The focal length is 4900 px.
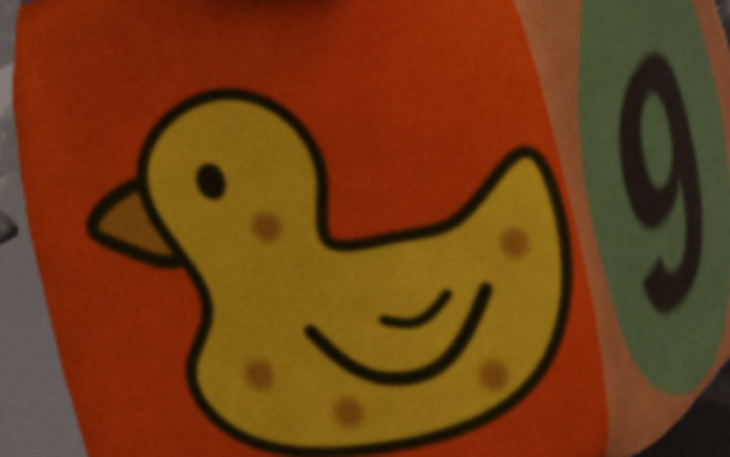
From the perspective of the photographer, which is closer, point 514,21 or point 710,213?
point 514,21

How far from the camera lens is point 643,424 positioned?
66.8 centimetres

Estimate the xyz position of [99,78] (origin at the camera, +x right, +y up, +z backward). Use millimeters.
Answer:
(-36, 20, -670)

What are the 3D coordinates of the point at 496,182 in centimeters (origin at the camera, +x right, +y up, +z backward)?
(1.7, 0.6, -65.1)

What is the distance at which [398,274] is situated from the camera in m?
0.659

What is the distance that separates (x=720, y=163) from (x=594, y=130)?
0.163 ft

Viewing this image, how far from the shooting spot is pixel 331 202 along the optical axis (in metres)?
0.659

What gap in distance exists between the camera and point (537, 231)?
0.651 m

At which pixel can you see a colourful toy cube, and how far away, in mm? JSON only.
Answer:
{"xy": [537, 176], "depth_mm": 649}

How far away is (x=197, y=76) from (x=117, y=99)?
0.044 feet

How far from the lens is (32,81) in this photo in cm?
67.6

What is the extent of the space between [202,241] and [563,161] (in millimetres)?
54

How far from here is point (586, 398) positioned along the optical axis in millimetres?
657

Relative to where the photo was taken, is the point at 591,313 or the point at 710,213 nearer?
the point at 591,313

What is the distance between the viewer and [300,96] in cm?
65.6

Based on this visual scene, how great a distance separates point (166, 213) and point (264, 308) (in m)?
0.019

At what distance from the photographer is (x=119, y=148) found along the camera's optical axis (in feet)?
2.201
